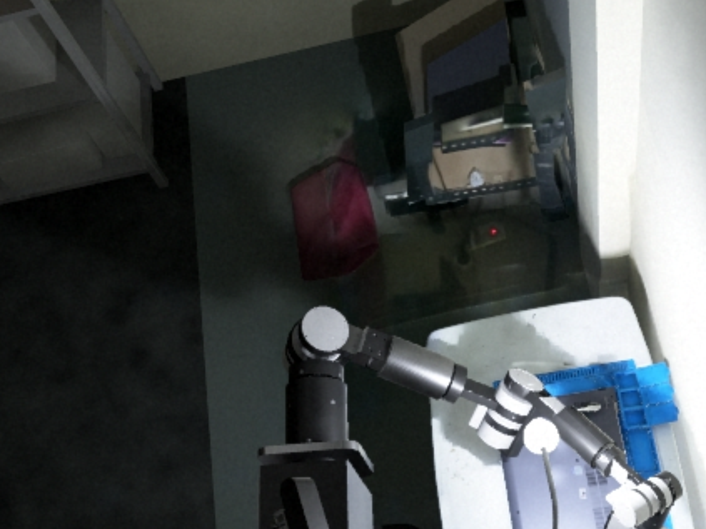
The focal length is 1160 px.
From where the picture was taken, the blue silicone repair mat seen at <633, 401> is about 8.2 ft away.
As the crow flies, the blue silicone repair mat seen at <633, 401> to the spot at <187, 249> is 5.6 ft.
Of the spot at <187, 249> and the spot at <334, 339>, the one nearer the lens is the spot at <334, 339>.
The spot at <630, 371> sits 8.3 ft from the camera.
The distance between the lens and the spot at <77, 399> is 11.7 ft.
Along the camera's viewing axis, the spot at <114, 336> is 12.0 ft out.
The depth of the spot at <406, 212> is 11.7 ft.
